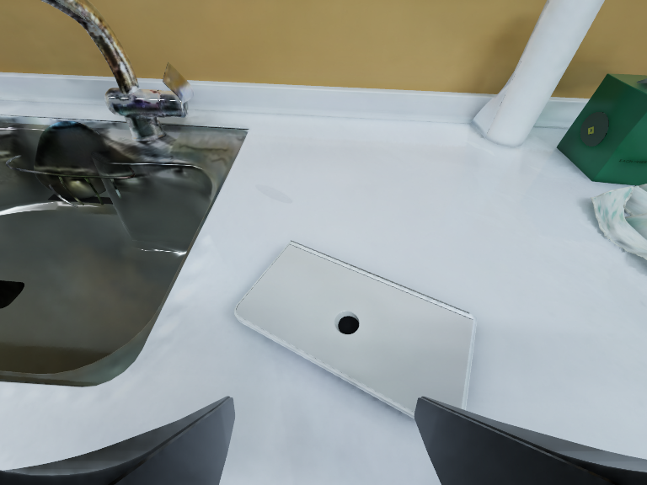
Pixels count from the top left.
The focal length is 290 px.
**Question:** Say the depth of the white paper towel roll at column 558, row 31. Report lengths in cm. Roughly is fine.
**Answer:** 43 centimetres

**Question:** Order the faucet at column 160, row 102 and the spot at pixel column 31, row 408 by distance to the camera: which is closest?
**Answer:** the spot at pixel column 31, row 408

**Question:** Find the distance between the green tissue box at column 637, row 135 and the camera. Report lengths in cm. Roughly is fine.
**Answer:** 43 centimetres

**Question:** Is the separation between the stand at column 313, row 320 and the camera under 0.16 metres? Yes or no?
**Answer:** no

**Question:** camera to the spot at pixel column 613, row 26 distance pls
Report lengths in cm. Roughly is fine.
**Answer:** 53 centimetres

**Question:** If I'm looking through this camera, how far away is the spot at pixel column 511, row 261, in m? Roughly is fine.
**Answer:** 0.34 metres

